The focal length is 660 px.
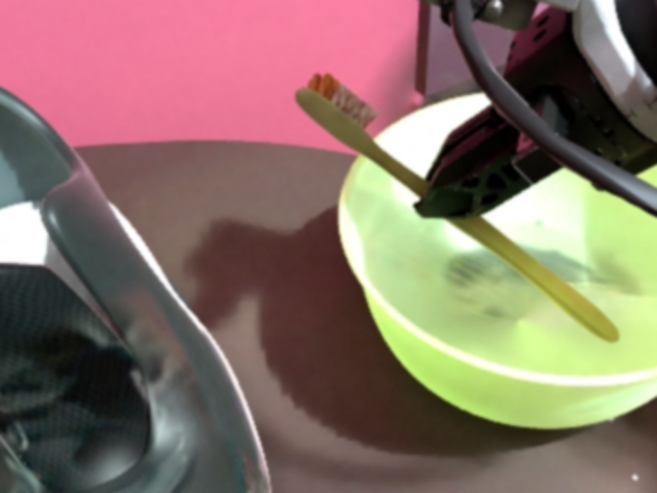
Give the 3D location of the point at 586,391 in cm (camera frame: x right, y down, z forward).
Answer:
(9.7, 5.4, 24.3)

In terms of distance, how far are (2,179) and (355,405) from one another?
0.22 m

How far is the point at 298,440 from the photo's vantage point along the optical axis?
32.0 cm

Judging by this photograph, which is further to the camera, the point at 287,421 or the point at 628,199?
the point at 287,421

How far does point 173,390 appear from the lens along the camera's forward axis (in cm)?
26.7

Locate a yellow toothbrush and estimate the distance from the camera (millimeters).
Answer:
(348, 115), 283 millimeters

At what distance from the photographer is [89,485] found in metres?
0.24

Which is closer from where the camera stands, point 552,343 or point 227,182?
point 552,343

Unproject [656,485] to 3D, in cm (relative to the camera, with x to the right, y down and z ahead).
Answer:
(14.9, 10.9, 29.3)

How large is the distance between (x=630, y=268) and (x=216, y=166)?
0.909 ft

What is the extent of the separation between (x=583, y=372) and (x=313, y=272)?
0.526 ft

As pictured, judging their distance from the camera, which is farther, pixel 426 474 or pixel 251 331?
pixel 251 331

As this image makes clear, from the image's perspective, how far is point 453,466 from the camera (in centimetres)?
30.6

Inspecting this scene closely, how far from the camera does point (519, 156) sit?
0.669ft

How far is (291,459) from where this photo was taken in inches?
12.34

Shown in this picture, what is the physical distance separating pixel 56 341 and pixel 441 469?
17.8cm

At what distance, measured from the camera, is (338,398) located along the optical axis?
0.34 metres

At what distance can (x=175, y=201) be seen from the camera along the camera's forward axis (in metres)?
0.45
